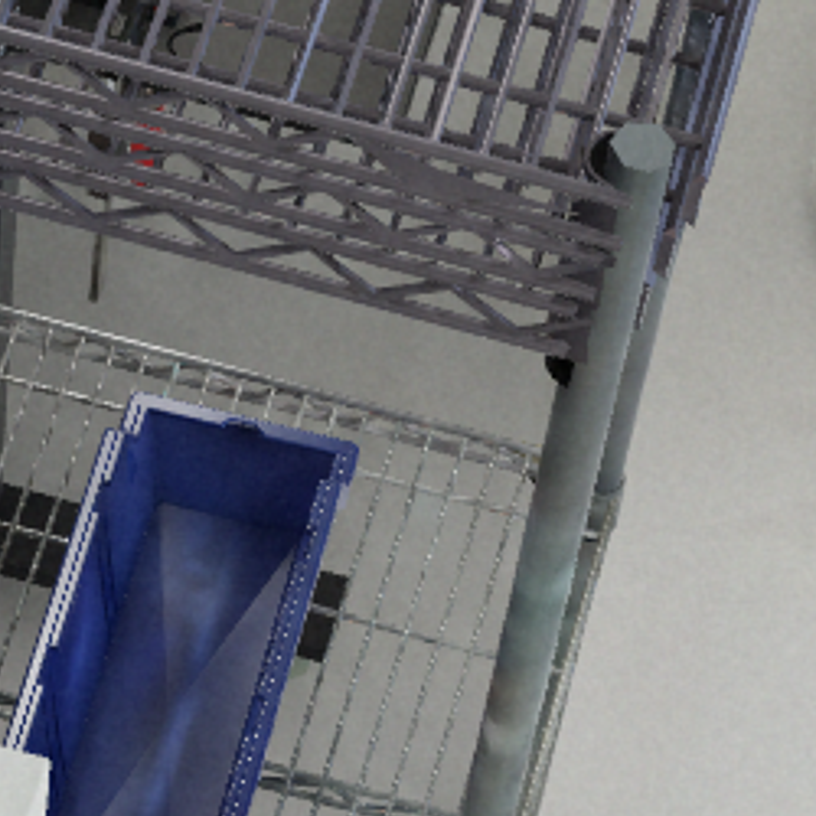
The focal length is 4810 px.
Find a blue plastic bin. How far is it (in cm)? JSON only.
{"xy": [220, 638], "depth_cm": 281.3}
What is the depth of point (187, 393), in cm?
379.6
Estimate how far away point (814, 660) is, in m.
3.732
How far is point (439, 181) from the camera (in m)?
1.903
